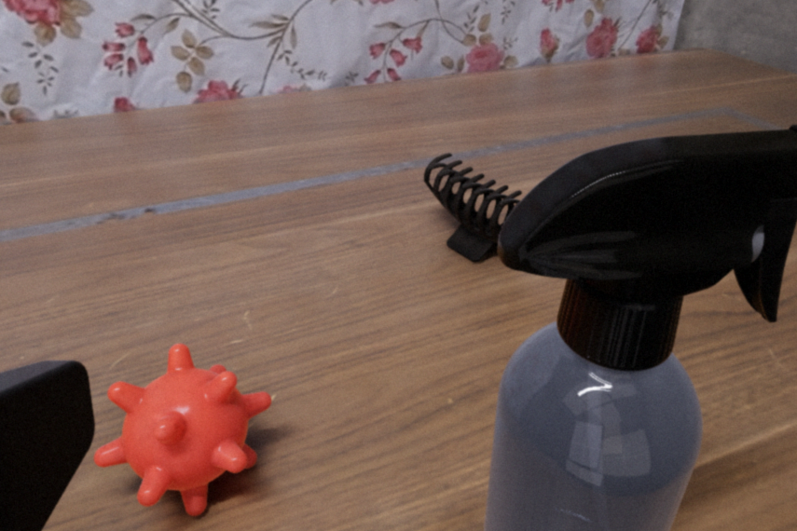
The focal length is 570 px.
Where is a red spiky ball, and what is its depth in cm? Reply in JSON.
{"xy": [175, 453], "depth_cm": 22.5}
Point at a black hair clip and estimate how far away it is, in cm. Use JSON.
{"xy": [480, 228], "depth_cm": 40.6}
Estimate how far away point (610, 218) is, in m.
0.134
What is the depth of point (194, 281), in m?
0.388
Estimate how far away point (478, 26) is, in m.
0.824
